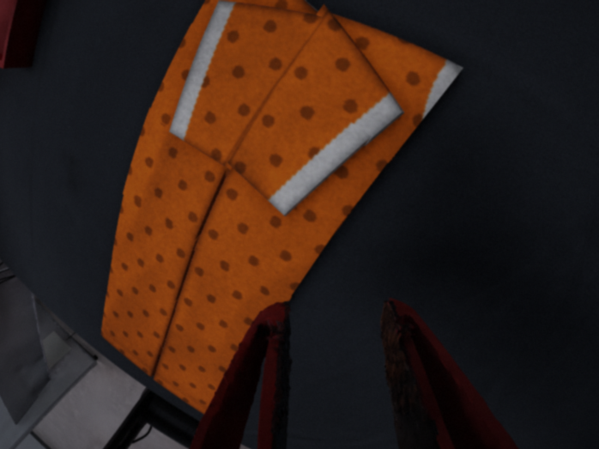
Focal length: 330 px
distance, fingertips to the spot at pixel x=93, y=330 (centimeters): 39
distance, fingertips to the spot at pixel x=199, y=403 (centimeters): 31
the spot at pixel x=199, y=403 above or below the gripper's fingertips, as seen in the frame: below
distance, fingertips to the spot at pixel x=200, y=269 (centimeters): 18
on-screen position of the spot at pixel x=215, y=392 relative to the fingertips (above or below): below
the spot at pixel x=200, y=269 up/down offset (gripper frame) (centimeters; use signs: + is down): 7
